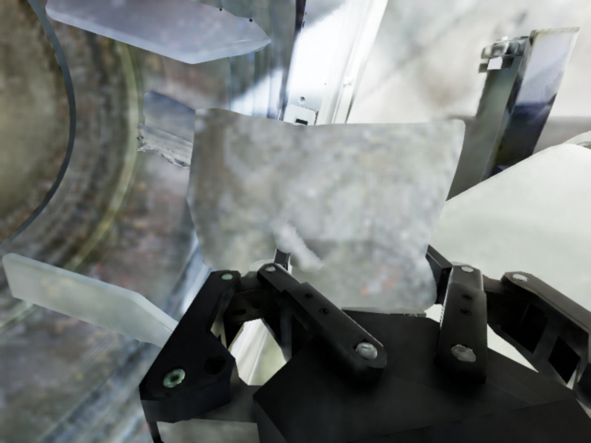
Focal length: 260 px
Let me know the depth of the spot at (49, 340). 44.9cm
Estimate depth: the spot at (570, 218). 20.3cm
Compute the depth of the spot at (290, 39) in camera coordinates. 40.4cm
